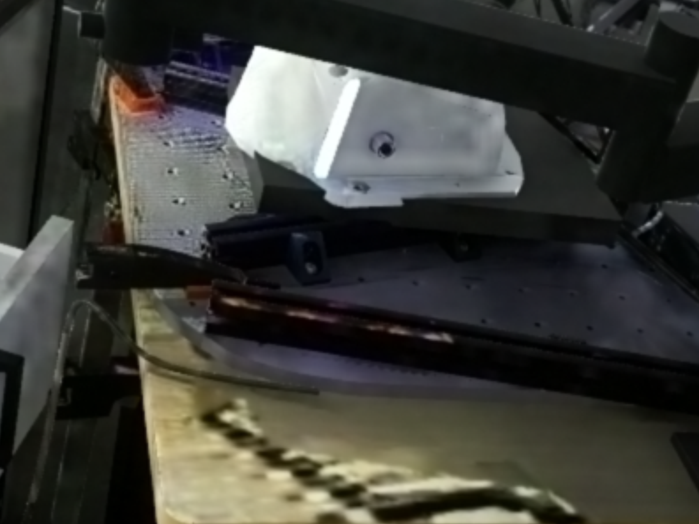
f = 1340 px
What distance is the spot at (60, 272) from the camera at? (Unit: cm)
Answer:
96.0 centimeters
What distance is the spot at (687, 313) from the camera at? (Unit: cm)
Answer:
98.5 centimeters
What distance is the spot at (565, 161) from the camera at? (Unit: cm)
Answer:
104.8 centimeters
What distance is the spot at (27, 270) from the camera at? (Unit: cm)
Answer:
89.6 centimeters
